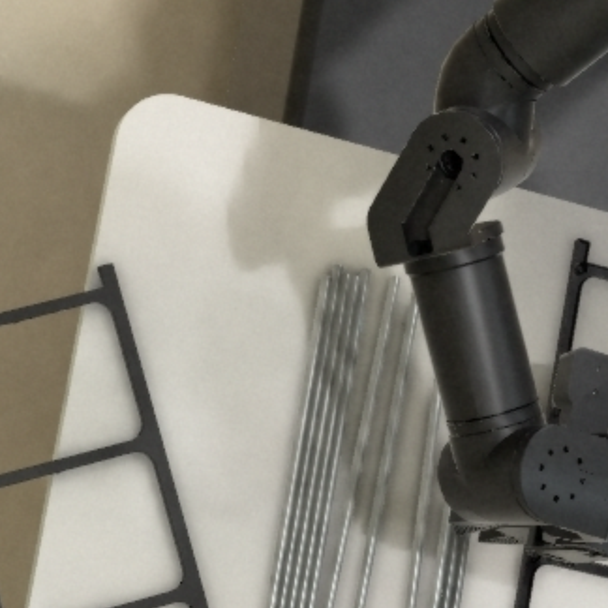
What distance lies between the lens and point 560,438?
291.7 cm

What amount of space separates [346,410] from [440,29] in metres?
0.562

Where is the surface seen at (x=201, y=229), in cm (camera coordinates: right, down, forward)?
(-8.7, -6.3, 326.1)

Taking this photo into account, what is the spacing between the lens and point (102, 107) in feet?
12.818

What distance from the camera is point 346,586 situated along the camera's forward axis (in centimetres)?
325.3

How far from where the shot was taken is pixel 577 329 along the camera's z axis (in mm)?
3364

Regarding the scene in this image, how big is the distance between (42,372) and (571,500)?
103.9 centimetres

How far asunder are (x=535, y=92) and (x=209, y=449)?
50.4 centimetres

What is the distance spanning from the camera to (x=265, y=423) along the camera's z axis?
3252 mm

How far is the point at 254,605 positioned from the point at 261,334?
0.232m

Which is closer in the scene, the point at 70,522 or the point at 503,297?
the point at 503,297

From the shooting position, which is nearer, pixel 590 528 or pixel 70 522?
pixel 590 528

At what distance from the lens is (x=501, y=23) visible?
2.881 metres

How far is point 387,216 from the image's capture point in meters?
2.898

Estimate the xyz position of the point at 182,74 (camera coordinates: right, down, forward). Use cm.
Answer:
(-12.5, -23.7, 394.2)

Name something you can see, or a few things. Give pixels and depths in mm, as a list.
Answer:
- silver metal rod (436, 593): 3270 mm

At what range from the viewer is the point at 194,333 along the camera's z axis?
10.642 feet

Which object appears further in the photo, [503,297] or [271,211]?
[271,211]
